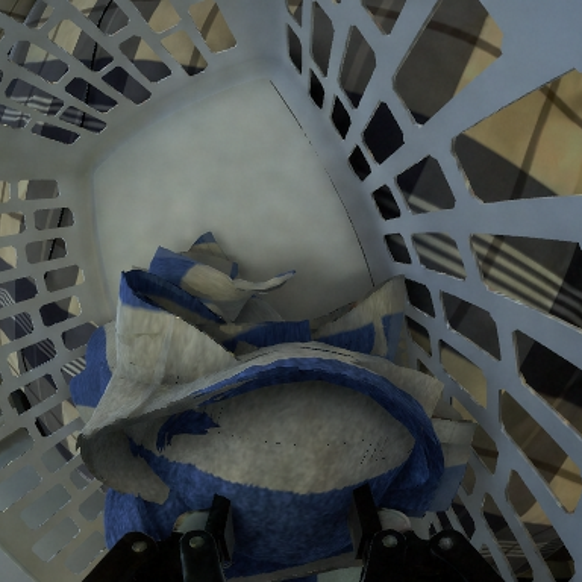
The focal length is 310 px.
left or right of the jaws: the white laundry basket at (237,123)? Pretty sure it's left.
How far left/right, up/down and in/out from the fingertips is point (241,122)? 0.043 m left, 0.202 m up and 0.169 m forward from the fingertips.
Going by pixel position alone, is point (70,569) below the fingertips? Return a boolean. True.
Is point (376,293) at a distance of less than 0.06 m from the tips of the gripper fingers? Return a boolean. False
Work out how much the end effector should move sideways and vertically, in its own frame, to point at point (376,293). Aligning the claw with point (376,293) in the end effector's frame takes 0.054 m right and 0.065 m up.
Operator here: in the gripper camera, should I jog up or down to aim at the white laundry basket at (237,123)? Up, in the camera frame.
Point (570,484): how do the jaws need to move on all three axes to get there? 0.319 m right, 0.150 m down and 0.047 m forward, gripper frame.
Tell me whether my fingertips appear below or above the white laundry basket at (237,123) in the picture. The fingertips appear below the white laundry basket at (237,123) in the picture.
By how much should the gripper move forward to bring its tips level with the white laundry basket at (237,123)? Still 0.170 m.
